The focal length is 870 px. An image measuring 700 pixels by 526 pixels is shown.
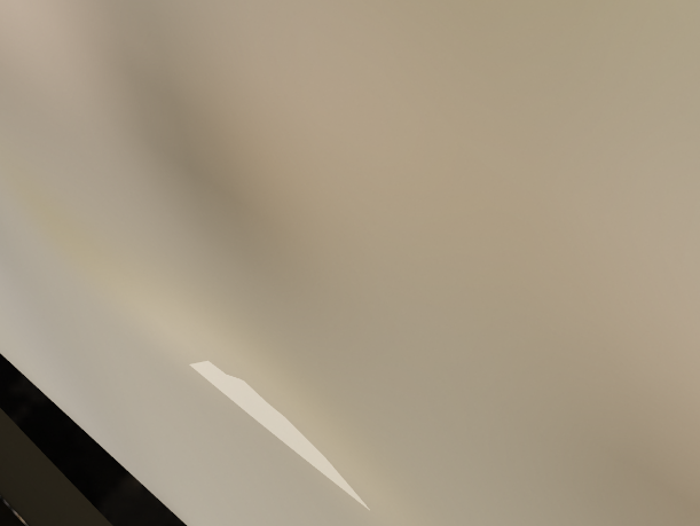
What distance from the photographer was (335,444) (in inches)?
19.03

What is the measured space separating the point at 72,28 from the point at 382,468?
264 millimetres

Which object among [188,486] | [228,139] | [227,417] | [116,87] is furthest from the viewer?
[188,486]

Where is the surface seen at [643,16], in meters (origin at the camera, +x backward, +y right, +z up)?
(-0.172, 0.057, 0.048)

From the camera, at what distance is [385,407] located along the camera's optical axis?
39.8 centimetres

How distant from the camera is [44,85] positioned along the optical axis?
1.357 feet

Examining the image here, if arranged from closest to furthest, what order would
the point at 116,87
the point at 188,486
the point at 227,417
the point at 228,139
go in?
1. the point at 228,139
2. the point at 116,87
3. the point at 227,417
4. the point at 188,486

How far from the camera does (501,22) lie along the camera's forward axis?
0.644ft

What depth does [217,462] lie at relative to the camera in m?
0.733

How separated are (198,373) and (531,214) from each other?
0.384 metres

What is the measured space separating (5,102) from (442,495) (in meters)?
0.313

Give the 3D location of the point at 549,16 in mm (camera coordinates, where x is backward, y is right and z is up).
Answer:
(-186, 42, 53)

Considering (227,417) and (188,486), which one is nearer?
(227,417)

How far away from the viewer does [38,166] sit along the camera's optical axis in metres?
0.511

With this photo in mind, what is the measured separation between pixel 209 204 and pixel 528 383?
159 millimetres

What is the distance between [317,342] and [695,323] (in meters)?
0.205

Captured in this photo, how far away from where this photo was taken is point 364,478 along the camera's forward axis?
489mm

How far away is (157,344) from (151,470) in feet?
1.531

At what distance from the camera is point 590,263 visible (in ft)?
0.765

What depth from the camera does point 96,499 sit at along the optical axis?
3.766 ft

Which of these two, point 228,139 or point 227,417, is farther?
point 227,417

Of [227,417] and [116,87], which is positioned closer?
[116,87]

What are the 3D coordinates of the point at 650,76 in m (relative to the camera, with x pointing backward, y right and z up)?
(-0.180, 0.061, 0.038)
